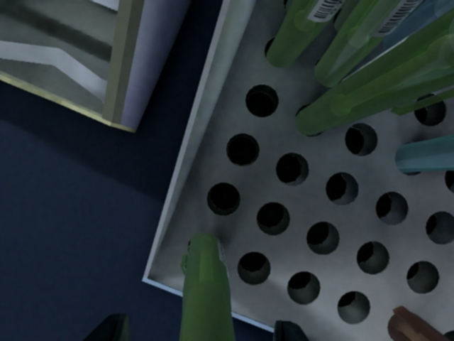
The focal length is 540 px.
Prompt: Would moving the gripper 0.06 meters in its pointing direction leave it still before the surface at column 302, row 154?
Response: yes

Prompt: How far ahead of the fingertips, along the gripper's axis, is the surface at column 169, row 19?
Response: 0.119 meters

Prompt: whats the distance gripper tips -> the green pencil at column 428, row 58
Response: 0.064 meters

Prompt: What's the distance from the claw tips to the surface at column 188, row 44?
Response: 0.141 meters

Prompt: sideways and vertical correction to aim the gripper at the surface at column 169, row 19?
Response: left: 0.016 meters / up: 0.034 meters

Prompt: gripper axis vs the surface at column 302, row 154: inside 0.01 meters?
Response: no

